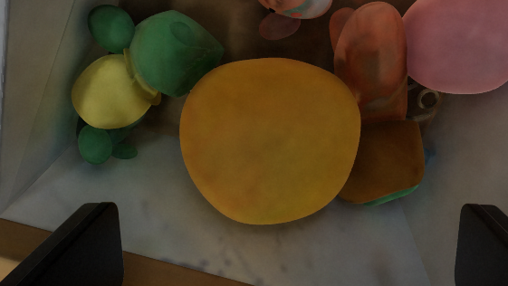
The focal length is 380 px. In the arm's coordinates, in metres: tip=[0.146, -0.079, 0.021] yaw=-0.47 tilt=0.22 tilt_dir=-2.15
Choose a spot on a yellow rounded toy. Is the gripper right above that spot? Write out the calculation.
Yellow rounded toy: at (231, 126)
Where the gripper would land: (287, 171)
Offset right in the image ≈ -0.018 m
Offset up in the image ≈ 0.011 m
Image right, in the arm's axes = (cos(yaw), sin(yaw)) = (cos(-0.47), sin(-0.47)) = (0.892, -0.453)
Image up, in the arm's axes = (-sin(yaw), cos(yaw)) = (0.453, 0.892)
Move = offset right × image right + offset up × image up = -0.018 × (0.892, -0.453) + 0.011 × (0.453, 0.892) = (-0.011, 0.018) m
Target = tip + move = (0.146, -0.079) + (-0.011, 0.018) = (0.135, -0.061) m
Length of the move = √((-0.011)² + 0.018²) = 0.021 m
Lined up (within 0.02 m)? 0.021 ≥ 0.02, so no
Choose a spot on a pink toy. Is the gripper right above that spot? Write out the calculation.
Pink toy: at (463, 35)
Where the gripper would land: (287, 171)
Offset right in the image ≈ 0.057 m
Offset up in the image ≈ 0.032 m
Image right, in the arm's axes = (cos(yaw), sin(yaw)) = (cos(-0.47), sin(-0.47)) = (0.892, -0.453)
Image up, in the arm's axes = (-sin(yaw), cos(yaw)) = (0.453, 0.892)
Move = offset right × image right + offset up × image up = 0.057 × (0.892, -0.453) + 0.032 × (0.453, 0.892) = (0.065, 0.003) m
Target = tip + move = (0.146, -0.079) + (0.065, 0.003) = (0.211, -0.076) m
Length of the move = √(0.065² + 0.003²) = 0.065 m
Lined up (within 0.02 m)? 0.065 ≥ 0.02, so no
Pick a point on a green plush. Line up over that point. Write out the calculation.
Green plush: at (167, 49)
Where the gripper would land: (287, 171)
Offset right in the image ≈ -0.040 m
Offset up in the image ≈ 0.029 m
Image right, in the arm's axes = (cos(yaw), sin(yaw)) = (cos(-0.47), sin(-0.47)) = (0.892, -0.453)
Image up, in the arm's axes = (-sin(yaw), cos(yaw)) = (0.453, 0.892)
Move = offset right × image right + offset up × image up = -0.040 × (0.892, -0.453) + 0.029 × (0.453, 0.892) = (-0.023, 0.044) m
Target = tip + move = (0.146, -0.079) + (-0.023, 0.044) = (0.123, -0.035) m
Length of the move = √((-0.023)² + 0.044²) = 0.050 m
Lined up before the move (within 0.02 m)? 0.050 ≥ 0.02, so no
